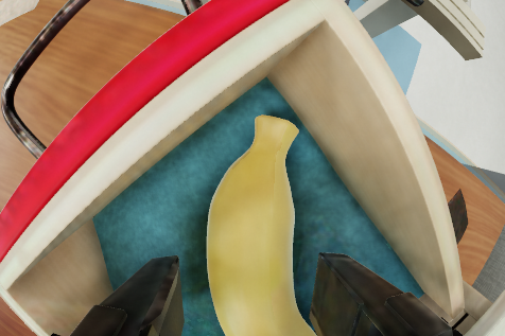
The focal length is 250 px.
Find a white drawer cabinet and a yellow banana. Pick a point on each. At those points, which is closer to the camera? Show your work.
White drawer cabinet: at (266, 10), depth ≈ 3.7 cm
Yellow banana: at (268, 307), depth ≈ 6.9 cm
Depths: 3.7 < 6.9
Answer: white drawer cabinet
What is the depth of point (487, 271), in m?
0.141
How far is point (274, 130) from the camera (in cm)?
8.2
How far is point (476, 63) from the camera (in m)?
0.801
